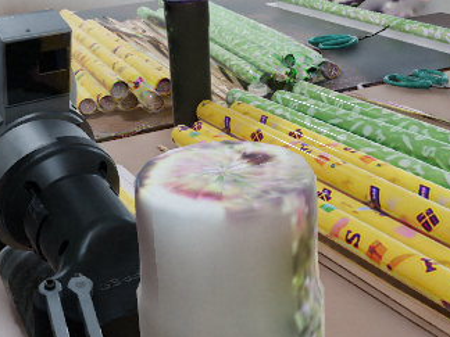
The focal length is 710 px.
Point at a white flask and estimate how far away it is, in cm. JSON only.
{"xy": [199, 254], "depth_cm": 21.3}
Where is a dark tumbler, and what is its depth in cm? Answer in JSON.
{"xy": [181, 22], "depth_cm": 91.3}
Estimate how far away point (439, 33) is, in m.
1.345
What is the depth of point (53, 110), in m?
0.398
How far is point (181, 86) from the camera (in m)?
0.950
